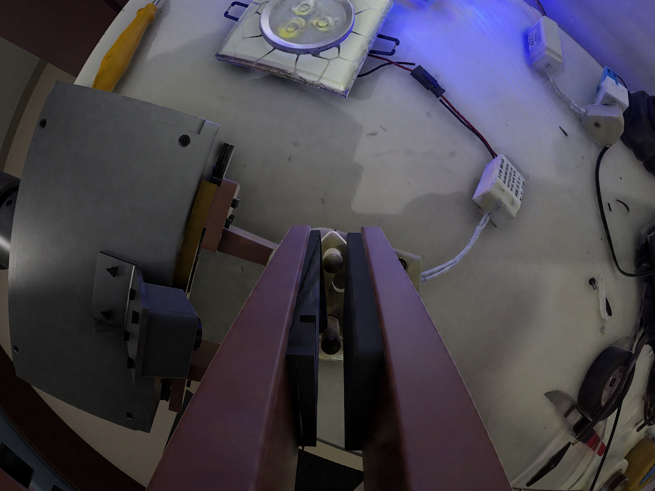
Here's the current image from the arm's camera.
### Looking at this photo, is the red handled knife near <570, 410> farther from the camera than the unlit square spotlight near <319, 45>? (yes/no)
yes

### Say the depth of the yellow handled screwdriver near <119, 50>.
13.6cm

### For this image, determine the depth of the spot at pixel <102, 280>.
8.7cm

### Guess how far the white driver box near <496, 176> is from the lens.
12.5cm

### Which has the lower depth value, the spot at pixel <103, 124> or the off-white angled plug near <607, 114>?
the spot at pixel <103, 124>

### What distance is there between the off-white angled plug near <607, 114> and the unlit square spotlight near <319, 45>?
19.6cm

